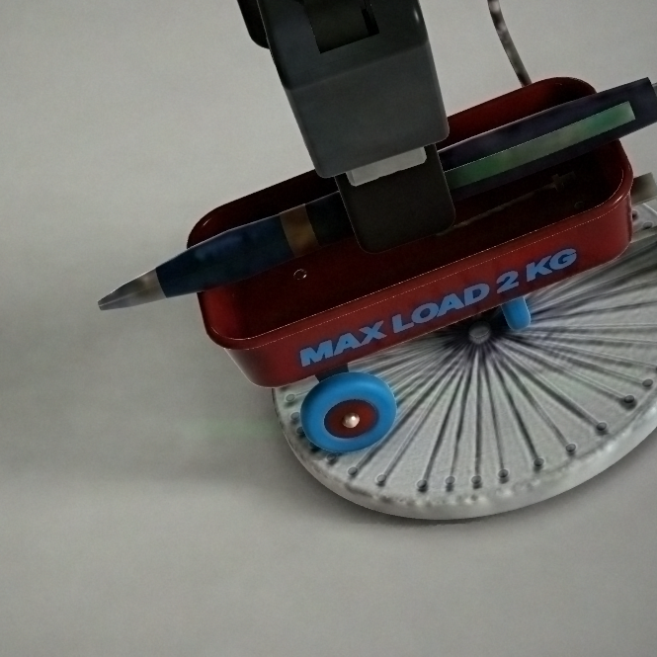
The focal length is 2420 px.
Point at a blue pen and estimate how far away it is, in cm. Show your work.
Pixel: (616, 115)
Edge pixels: (561, 104), (579, 154)
Span in pixels = √((579 − 561)² + (154 − 104)²) = 53 px
Real span ≈ 1.2 cm
Depth = focal length × real span / span in pixels = 2420 × 1.2 / 53 = 54.8 cm
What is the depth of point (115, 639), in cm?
54.5
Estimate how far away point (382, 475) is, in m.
0.540
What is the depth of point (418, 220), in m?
0.518
